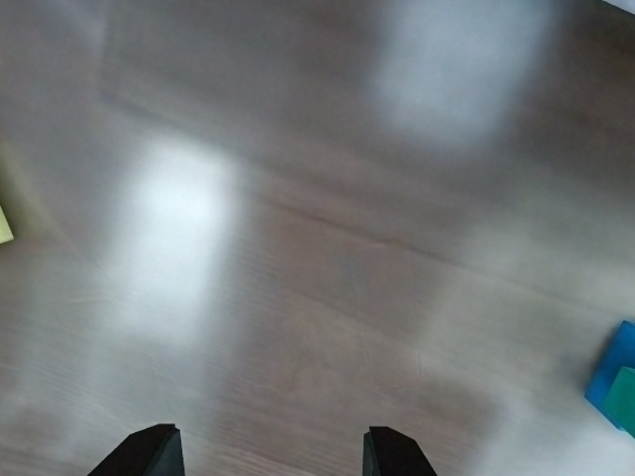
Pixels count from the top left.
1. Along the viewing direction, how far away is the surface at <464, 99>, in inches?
7.2 in
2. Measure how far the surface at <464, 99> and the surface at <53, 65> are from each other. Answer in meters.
0.227 m
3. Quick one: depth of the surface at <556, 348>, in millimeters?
222 mm
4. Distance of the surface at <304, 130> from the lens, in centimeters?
18.9 cm
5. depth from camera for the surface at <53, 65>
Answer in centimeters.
18.3 cm
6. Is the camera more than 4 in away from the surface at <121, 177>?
yes
